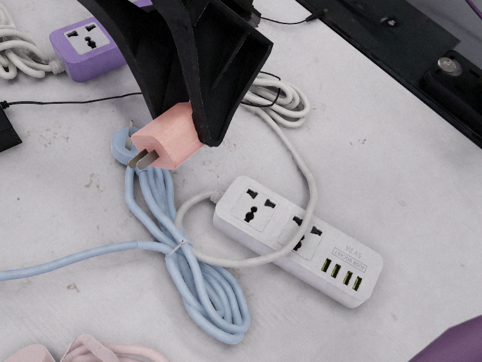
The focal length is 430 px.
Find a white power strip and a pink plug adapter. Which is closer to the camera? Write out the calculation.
White power strip: at (326, 268), depth ≈ 39.1 cm
Pink plug adapter: at (162, 147), depth ≈ 27.1 cm
Comparison: 27.1 < 39.1
Answer: pink plug adapter
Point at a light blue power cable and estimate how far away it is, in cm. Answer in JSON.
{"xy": [71, 260], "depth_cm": 31.9}
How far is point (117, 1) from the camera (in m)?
0.286
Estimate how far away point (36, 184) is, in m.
0.394
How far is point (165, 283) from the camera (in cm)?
37.6
